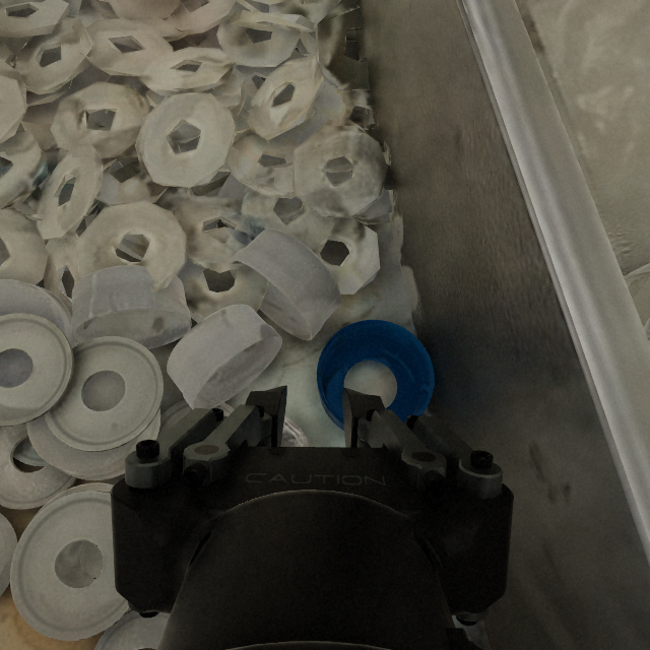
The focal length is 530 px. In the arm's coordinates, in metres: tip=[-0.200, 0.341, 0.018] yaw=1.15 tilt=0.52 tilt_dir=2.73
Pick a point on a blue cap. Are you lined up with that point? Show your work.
Blue cap: pixel (340, 352)
Spot straight below the gripper: (313, 414)
Offset right in the picture ≈ 0.014 m
Offset up in the picture ≈ 0.035 m
Picture right, in the arm's axes = (cos(yaw), sin(yaw)) = (cos(1.15), sin(1.15)) = (0.408, 0.913)
Picture up, in the arm's axes = (-sin(yaw), cos(yaw)) = (-0.913, 0.408)
Move = offset right * picture right + offset up * picture up = 0.014 * (0.408, 0.913) + 0.035 * (-0.913, 0.408) = (-0.026, 0.027) m
Target = tip + move = (-0.200, 0.341) + (-0.026, 0.027) = (-0.226, 0.368) m
Length of the move = sqrt((-0.026)^2 + 0.027^2) = 0.037 m
Lined up (within 0.02 m)? 0.037 >= 0.02, so no
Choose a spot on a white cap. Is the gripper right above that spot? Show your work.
White cap: pixel (284, 264)
Spot straight below the gripper: (313, 414)
Offset right in the picture ≈ -0.016 m
Offset up in the picture ≈ 0.061 m
Picture right, in the arm's axes = (cos(yaw), sin(yaw)) = (cos(1.15), sin(1.15)) = (0.408, 0.913)
Picture up, in the arm's axes = (-sin(yaw), cos(yaw)) = (-0.913, 0.408)
Move = offset right * picture right + offset up * picture up = -0.016 * (0.408, 0.913) + 0.061 * (-0.913, 0.408) = (-0.062, 0.010) m
Target = tip + move = (-0.200, 0.341) + (-0.062, 0.010) = (-0.262, 0.351) m
Length of the move = sqrt((-0.062)^2 + 0.010^2) = 0.063 m
Lined up (within 0.02 m)? 0.063 >= 0.02, so no
